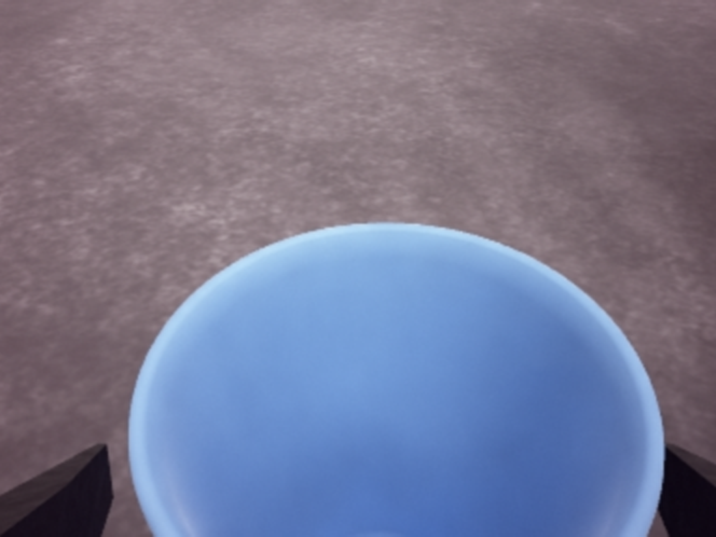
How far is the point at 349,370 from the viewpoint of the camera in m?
0.150

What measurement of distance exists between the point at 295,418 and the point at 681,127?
30.5 cm

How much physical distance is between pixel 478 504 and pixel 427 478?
0.048ft

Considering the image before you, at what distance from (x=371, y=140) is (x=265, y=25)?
17.2 cm

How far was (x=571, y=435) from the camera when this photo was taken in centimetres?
12.2

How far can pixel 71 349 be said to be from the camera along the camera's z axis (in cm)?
24.8

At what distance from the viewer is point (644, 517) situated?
87 mm

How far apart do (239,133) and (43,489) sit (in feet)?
0.962

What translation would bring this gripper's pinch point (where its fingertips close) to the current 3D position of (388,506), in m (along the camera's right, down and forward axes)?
(0.004, 0.030, 0.073)

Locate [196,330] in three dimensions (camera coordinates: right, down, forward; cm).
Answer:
(-2.8, 1.1, 11.6)

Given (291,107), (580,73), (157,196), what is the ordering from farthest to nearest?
1. (580,73)
2. (291,107)
3. (157,196)

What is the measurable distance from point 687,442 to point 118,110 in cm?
32.8

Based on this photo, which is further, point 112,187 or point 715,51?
point 715,51

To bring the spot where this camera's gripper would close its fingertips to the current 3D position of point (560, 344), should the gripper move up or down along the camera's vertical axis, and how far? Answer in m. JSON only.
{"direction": "up", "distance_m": 0.020}

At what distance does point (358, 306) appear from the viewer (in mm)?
140

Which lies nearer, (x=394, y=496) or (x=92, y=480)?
(x=92, y=480)

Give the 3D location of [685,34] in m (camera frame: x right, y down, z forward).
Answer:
(0.221, -0.158, 0.455)

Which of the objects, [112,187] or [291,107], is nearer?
[112,187]

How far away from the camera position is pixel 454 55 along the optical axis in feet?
1.424

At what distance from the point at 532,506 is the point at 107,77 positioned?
37.4cm

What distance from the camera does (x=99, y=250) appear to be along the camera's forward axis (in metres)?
0.290

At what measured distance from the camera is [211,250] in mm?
289

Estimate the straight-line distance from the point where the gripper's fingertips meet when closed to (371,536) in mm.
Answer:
89

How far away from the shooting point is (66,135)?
0.362 meters

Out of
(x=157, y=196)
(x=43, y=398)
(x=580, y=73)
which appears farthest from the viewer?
(x=580, y=73)

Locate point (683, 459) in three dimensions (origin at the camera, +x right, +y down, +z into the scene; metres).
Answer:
(0.048, 0.028, 0.100)

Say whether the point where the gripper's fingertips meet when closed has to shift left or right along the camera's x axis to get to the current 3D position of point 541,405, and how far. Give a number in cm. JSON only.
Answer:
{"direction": "right", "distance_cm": 3.1}
